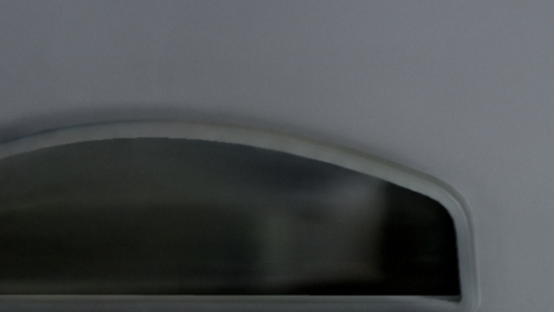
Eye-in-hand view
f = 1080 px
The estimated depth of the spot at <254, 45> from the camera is 16.4cm.
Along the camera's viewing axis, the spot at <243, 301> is 17.0cm out.
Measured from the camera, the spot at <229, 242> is 18.5cm away.
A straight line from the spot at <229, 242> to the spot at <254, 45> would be 3.8cm long.
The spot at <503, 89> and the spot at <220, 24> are 4.4cm apart.
